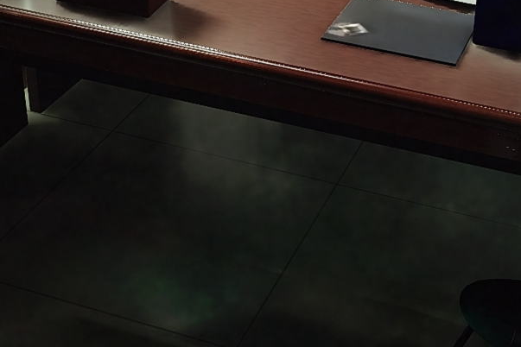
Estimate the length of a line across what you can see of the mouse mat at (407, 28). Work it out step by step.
Real size ≈ 19.2 cm
Endpoints: (338, 15), (468, 41)
Size in the image = √((468 − 338)² + (41 − 15)²) = 133 px
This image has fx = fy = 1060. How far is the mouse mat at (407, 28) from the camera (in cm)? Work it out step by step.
Distance = focal length × real size / size in the image = 1060 × 19.2 / 133 = 153.0 cm
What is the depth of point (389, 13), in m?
1.544
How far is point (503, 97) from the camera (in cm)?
135.5
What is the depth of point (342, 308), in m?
2.136
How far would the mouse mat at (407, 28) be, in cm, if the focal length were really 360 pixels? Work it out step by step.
Distance = focal length × real size / size in the image = 360 × 19.2 / 133 = 52.0 cm
